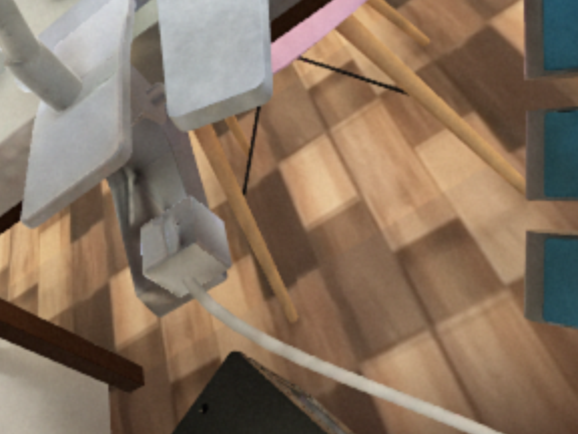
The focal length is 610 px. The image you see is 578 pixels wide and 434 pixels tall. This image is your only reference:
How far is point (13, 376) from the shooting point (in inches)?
38.50

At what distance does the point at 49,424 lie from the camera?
99.5 cm

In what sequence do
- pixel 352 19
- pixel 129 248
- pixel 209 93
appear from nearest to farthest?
pixel 209 93
pixel 129 248
pixel 352 19

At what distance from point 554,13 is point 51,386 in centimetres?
106.6

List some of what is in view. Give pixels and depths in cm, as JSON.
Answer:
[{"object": "grey nail file", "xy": [219, 57], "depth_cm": 10.6}, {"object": "pink chair", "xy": [287, 51], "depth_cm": 67.4}, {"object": "white clamp desk lamp", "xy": [89, 103], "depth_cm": 11.6}]

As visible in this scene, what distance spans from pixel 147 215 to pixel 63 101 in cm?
3.2

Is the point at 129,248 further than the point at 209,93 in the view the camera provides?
Yes

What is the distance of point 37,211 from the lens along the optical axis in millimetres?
104

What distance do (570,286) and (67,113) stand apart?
5.13 inches

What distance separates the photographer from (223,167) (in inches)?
33.09

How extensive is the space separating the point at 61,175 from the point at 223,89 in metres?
0.033

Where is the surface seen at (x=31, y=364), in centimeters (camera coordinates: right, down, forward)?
(-44.9, 25.6, 102.7)

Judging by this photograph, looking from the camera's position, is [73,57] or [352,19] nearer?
[73,57]

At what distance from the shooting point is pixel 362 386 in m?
0.129

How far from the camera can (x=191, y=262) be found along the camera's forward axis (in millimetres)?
122

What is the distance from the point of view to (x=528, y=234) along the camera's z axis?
17.5 cm

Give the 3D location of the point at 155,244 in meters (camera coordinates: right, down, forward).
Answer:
(-0.028, 0.006, 0.124)

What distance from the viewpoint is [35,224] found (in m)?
0.105
